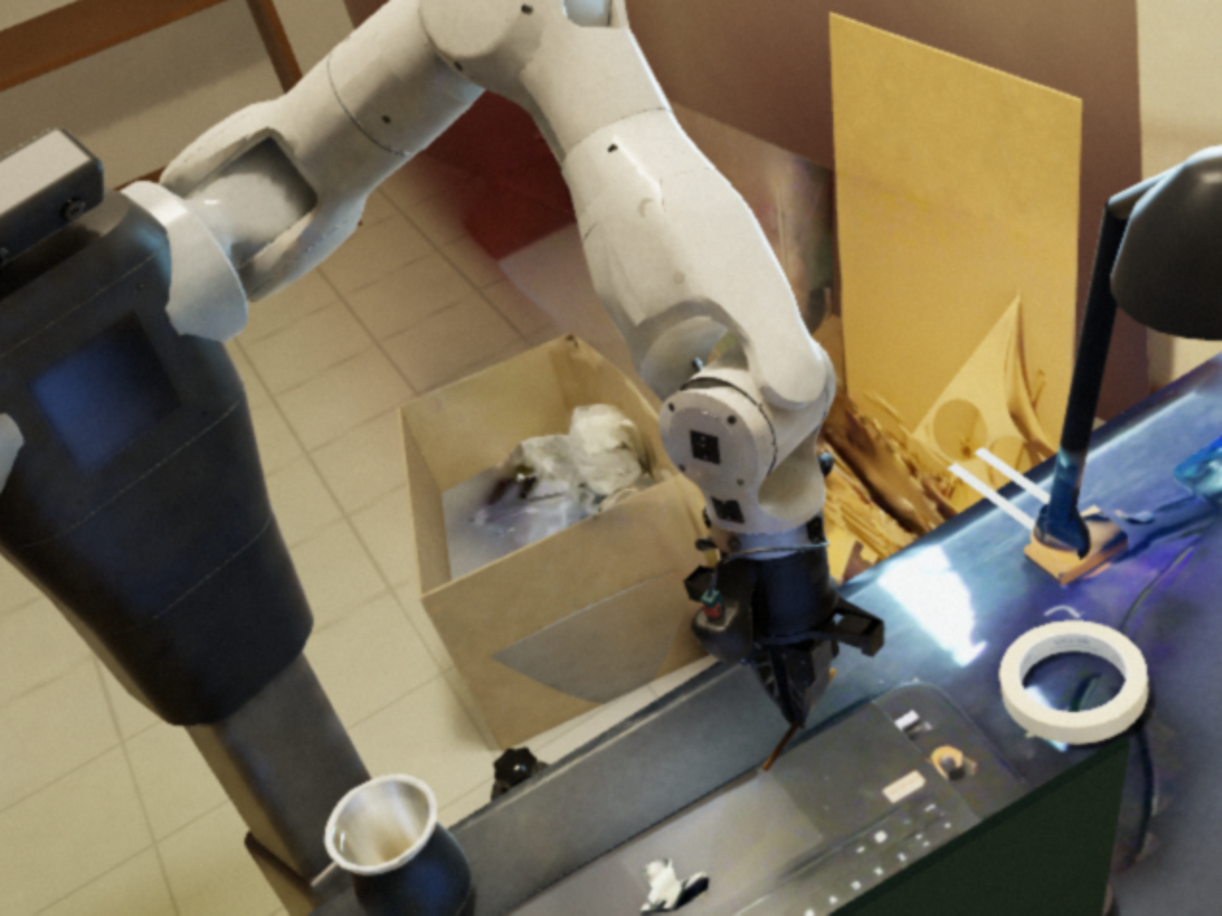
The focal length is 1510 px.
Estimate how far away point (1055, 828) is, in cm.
79.0
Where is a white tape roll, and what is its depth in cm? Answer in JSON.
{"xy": [1088, 632], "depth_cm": 114.1}
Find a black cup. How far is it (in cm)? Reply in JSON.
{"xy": [401, 814], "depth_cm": 111.1}
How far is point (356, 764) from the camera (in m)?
1.356
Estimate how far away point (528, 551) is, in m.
2.059
